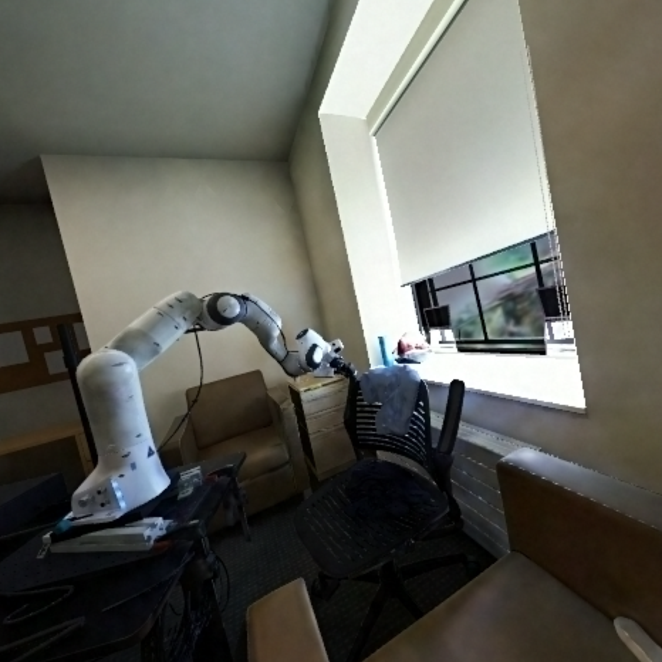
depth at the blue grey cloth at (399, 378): 1.0 metres
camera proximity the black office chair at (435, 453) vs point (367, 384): the black office chair at (435, 453)
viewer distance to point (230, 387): 2.1 metres
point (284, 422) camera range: 1.7 metres
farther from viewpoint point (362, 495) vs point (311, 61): point (311, 61)
